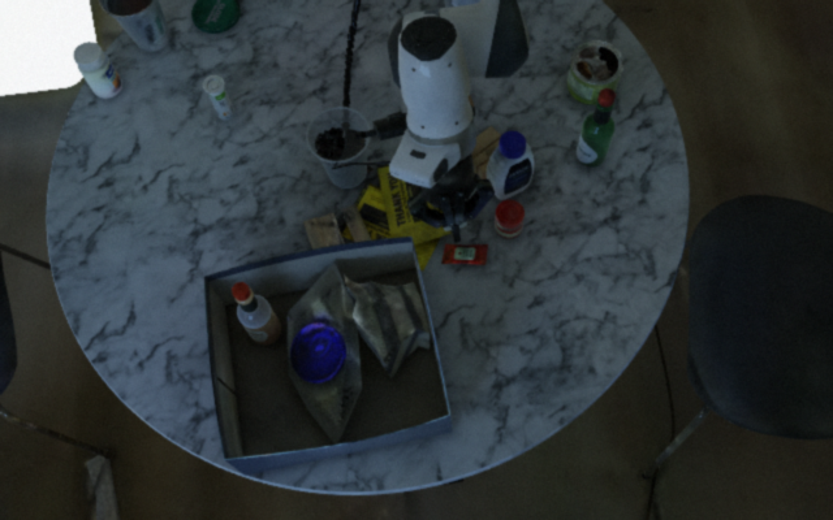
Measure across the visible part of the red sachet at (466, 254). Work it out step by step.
True size: about 6.8 cm
Opposite edges: (442, 254), (486, 254)
Size in the image = 486 - 442 = 44 px
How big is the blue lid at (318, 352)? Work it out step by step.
True size: about 8.7 cm
Opposite edges: (318, 322), (318, 383)
Size in the image = 383 - 322 = 61 px
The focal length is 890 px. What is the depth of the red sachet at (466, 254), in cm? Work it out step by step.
Distance = focal length * true size / size in the image = 890 * 6.8 / 44 = 137.5 cm
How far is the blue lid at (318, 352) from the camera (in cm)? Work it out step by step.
Distance = focal length * true size / size in the image = 890 * 8.7 / 61 = 126.9 cm
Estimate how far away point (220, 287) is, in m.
1.304
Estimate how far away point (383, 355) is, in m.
1.223
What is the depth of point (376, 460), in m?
1.264
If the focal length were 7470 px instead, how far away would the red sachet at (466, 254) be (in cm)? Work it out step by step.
Distance = focal length * true size / size in the image = 7470 * 6.8 / 44 = 1154.5 cm
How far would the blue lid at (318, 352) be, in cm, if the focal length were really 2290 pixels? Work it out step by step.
Distance = focal length * true size / size in the image = 2290 * 8.7 / 61 = 326.6 cm
